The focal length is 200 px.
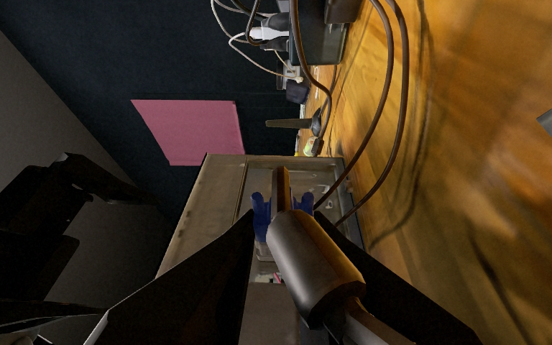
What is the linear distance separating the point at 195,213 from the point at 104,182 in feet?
0.27

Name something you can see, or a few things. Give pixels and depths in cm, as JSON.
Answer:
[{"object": "dark rectangular slab", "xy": [299, 96], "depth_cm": 70.5}, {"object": "black antenna", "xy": [309, 122], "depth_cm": 45.0}]

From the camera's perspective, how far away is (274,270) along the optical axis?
181 mm

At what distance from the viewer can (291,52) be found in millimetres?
254

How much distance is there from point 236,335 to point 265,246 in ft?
0.16

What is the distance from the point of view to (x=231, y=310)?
86mm

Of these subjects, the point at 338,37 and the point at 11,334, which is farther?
the point at 11,334

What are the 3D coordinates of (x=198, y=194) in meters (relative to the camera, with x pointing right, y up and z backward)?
(-0.086, -0.024, -0.220)

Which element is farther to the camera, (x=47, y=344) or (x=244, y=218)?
(x=47, y=344)

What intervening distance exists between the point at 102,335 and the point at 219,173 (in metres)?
0.21

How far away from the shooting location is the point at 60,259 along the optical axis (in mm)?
185

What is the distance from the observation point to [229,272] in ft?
0.22

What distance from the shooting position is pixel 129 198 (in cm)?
20.8

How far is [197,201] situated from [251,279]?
96 mm

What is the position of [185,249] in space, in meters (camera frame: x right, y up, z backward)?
(-0.082, -0.069, -0.180)

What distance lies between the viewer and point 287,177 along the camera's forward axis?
83 millimetres

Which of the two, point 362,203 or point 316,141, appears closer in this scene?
point 362,203

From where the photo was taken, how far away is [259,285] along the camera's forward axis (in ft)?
0.53
